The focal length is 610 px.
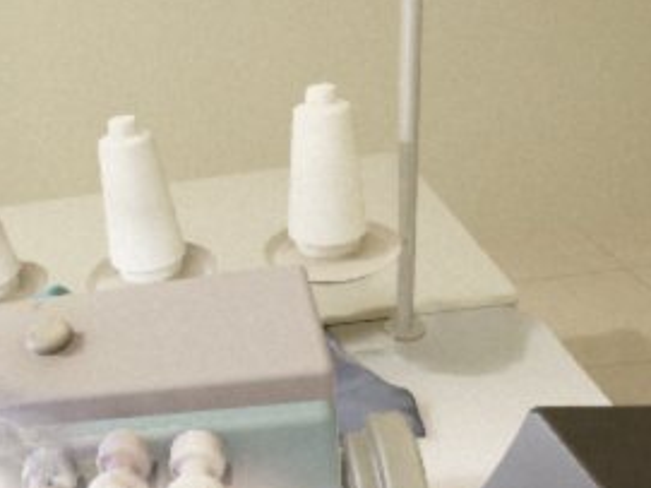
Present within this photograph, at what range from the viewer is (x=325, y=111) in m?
0.483

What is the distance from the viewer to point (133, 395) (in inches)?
9.29

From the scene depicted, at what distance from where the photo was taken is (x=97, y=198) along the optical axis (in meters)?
1.031

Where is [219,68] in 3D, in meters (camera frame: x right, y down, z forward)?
(-0.356, -0.561, 2.016)

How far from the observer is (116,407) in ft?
0.781

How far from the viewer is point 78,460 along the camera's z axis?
0.237 meters

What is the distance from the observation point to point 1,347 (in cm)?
26.4

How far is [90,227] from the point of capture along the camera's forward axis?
922mm

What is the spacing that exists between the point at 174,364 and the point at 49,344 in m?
0.059

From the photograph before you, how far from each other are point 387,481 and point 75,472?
0.527 ft

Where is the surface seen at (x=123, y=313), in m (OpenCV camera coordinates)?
(-0.099, 0.034, 0.286)

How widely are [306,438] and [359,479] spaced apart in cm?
9.2

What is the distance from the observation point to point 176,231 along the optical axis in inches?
20.19

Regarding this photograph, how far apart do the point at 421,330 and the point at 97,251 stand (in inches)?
18.83

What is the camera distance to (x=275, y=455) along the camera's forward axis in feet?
0.826

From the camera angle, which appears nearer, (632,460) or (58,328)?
(632,460)

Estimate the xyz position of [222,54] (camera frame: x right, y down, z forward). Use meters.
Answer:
(-0.344, -0.601, 1.999)

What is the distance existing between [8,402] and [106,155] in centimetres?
27.6

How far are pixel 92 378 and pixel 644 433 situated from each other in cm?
22.6
